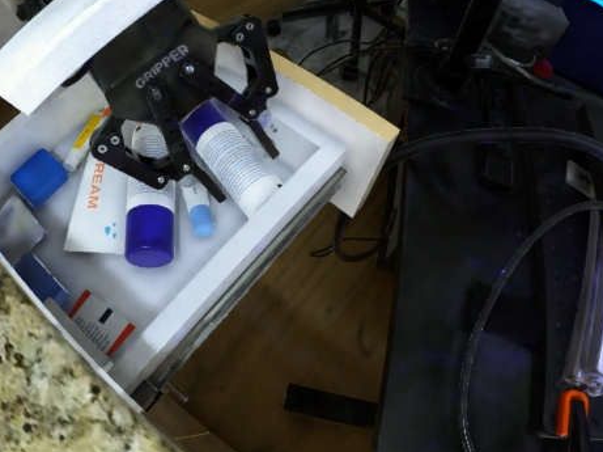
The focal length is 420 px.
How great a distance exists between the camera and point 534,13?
0.382m

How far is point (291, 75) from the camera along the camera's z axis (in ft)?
1.008

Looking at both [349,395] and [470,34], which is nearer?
[470,34]

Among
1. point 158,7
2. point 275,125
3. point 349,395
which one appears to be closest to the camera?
point 158,7

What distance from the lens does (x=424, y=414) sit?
27.5cm

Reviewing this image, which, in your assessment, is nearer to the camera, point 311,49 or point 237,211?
point 237,211

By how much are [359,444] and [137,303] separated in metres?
0.804

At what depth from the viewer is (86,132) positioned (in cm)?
34.8

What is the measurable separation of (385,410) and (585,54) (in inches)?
21.65

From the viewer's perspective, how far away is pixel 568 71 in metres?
0.505

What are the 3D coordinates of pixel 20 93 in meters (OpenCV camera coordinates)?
(-0.107, -0.054, 0.131)

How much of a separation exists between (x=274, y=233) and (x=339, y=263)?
0.827 meters

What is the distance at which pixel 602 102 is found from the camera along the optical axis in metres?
0.360

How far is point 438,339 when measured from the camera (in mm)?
303

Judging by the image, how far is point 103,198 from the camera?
0.312 metres

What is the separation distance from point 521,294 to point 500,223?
69 millimetres

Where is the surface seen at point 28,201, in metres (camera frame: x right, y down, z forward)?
(-0.232, -0.026, 0.304)
